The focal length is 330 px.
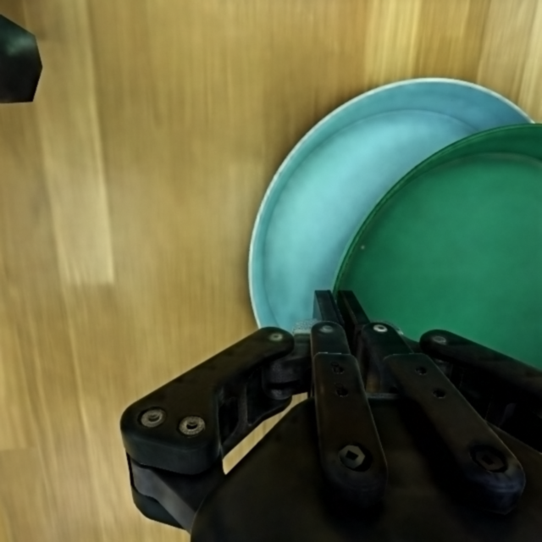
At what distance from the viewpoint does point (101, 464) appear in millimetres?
206

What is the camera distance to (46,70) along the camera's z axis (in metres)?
0.15

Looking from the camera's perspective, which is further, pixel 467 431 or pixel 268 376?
pixel 268 376

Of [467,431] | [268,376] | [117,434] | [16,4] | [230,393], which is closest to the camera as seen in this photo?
[467,431]

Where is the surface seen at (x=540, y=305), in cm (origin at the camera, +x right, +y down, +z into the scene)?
(15.8, 2.0, 19.4)

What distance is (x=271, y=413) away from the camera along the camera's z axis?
111 mm

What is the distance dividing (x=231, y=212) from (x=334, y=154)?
0.06 metres

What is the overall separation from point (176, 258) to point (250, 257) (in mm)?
46

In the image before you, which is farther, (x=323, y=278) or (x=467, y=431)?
(x=323, y=278)

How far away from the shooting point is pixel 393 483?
0.209ft

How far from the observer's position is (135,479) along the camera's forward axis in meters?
0.08

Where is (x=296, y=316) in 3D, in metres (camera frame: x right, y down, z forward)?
(0.015, 0.027, 0.198)

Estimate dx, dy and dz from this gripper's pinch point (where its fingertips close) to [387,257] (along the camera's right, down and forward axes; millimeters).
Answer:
(31, -26, 10)

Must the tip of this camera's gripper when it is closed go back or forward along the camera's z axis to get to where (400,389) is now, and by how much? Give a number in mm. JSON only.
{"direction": "back", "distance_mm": 77}

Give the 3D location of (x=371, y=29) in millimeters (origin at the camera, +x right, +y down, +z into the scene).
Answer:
(51, -123, 168)

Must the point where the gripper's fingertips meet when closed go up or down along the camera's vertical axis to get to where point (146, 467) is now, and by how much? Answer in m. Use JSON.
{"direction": "down", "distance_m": 0.026}

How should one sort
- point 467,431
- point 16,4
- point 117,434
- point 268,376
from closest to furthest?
point 467,431
point 268,376
point 16,4
point 117,434

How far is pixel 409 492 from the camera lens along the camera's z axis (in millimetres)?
62

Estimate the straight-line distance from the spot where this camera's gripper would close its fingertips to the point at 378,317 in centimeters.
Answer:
3.5

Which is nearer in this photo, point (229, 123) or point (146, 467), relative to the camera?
point (146, 467)

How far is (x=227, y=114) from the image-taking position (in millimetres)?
168

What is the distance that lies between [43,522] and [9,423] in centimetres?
7.5

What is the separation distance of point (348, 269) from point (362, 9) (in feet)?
0.43

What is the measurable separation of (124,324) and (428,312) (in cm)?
17.1

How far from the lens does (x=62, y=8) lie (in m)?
0.15

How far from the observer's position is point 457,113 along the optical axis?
7.04 inches
